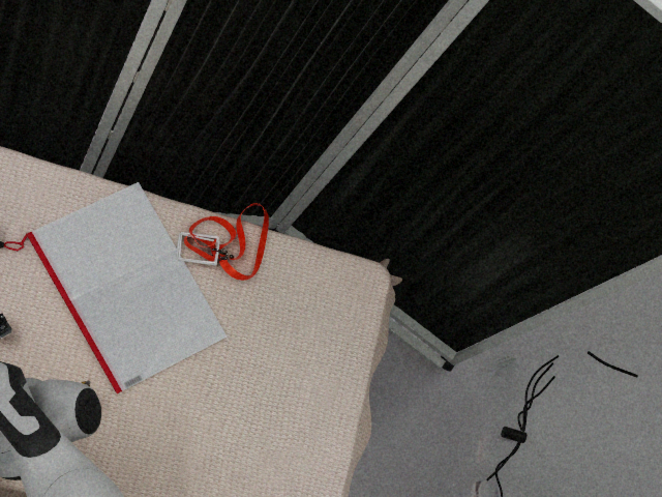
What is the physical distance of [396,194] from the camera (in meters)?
3.006

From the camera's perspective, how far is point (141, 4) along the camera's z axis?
2.312 m

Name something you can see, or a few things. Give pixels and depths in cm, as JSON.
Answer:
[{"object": "orange lanyard", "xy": [221, 255], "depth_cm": 271.5}, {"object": "translucent white pouch", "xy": [123, 276], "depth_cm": 265.5}]

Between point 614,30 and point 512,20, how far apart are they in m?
0.197

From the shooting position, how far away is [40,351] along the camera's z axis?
2.596 metres

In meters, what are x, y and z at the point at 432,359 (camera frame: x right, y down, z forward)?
(0.240, 0.262, 3.536)

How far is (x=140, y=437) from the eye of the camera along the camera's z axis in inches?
102.71

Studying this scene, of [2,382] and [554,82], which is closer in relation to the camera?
[2,382]

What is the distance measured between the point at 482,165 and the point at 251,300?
0.483 metres

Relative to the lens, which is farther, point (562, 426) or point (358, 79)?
point (562, 426)

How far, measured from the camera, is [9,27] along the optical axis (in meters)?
2.566

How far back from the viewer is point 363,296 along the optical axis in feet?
9.147

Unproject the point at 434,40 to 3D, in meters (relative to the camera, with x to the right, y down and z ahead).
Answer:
(0.169, -0.337, 2.440)

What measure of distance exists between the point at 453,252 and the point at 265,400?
59.5cm

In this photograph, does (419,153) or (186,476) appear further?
(419,153)

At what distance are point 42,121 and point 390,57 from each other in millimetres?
777

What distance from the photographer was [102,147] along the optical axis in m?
2.947

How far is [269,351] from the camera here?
2.711m
